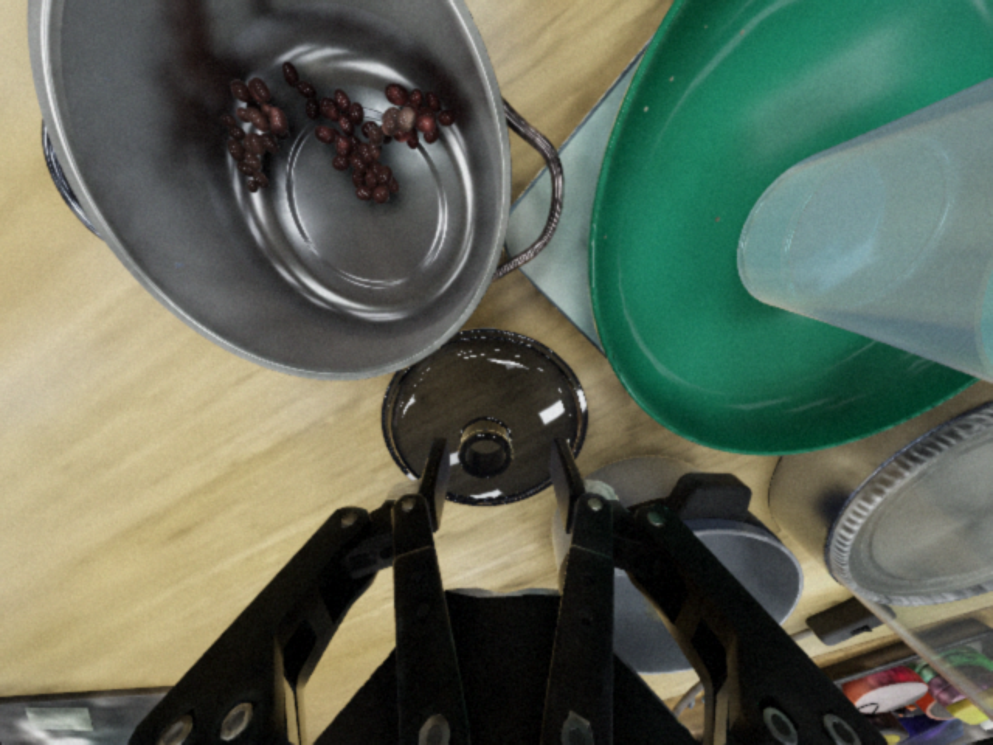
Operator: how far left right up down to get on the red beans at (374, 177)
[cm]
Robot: 5.1 cm left, 12.2 cm up
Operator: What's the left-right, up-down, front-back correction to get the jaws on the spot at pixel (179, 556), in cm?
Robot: 23.4 cm left, 11.2 cm down, 2.0 cm forward
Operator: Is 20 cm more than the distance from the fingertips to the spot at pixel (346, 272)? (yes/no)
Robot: Yes
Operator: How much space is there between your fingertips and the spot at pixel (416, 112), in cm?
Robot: 14.8 cm
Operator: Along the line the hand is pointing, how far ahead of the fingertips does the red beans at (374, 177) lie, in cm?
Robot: 1.5 cm
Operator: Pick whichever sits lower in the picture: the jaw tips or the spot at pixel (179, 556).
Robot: The spot at pixel (179, 556)
